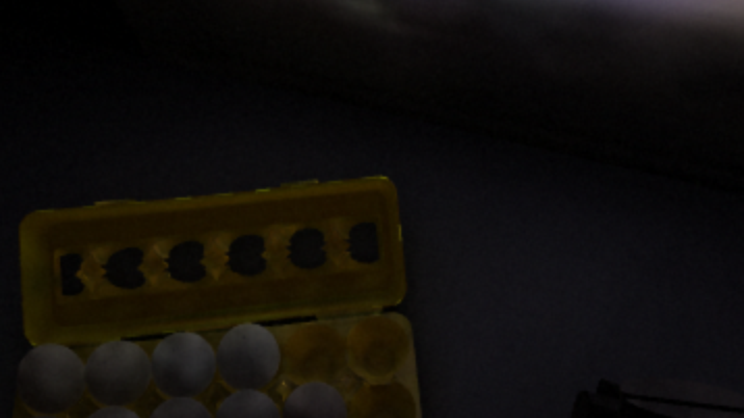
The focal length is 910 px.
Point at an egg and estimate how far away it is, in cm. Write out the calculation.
Location: (183, 362)
Edge pixels: (149, 364), (215, 364)
Size in pixels = 215 - 149 = 66 px
True size ≈ 4.2 cm
Depth = focal length · true size / size in pixels = 910 · 4.2 / 66 = 57.9 cm
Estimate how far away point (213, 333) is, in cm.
63.4
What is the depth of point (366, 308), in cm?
64.2
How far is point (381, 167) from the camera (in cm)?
74.7
